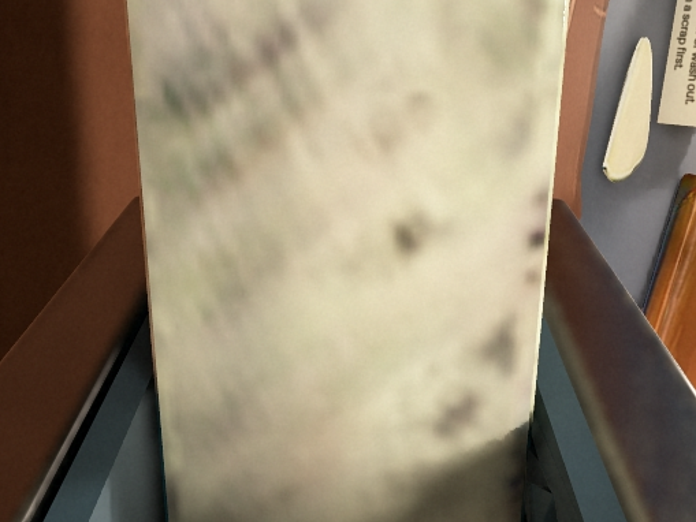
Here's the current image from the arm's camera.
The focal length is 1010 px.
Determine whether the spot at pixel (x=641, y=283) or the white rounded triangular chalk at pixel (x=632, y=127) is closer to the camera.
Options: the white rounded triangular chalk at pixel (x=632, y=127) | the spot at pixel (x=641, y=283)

the white rounded triangular chalk at pixel (x=632, y=127)

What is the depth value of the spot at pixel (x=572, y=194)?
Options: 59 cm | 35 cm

35 cm

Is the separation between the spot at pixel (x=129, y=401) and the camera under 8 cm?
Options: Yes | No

Yes

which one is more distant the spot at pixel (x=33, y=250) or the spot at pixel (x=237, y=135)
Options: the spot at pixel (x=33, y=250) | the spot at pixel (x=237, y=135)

the spot at pixel (x=33, y=250)

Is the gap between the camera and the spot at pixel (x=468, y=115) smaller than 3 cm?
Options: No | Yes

No

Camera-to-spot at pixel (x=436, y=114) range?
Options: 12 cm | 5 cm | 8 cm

5 cm

